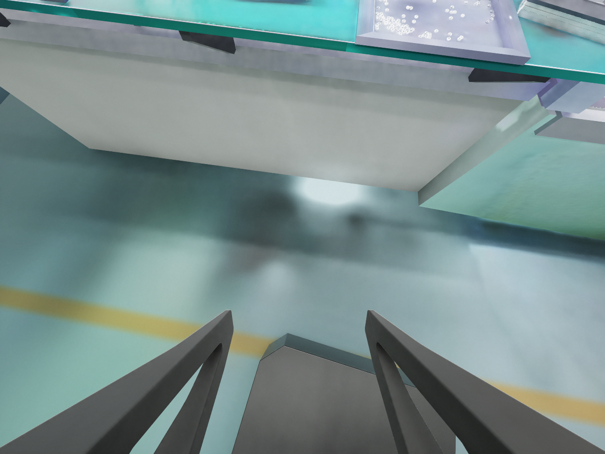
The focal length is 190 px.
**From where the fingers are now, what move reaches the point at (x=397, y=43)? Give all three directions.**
right 0.159 m, up 0.256 m, forward 0.312 m

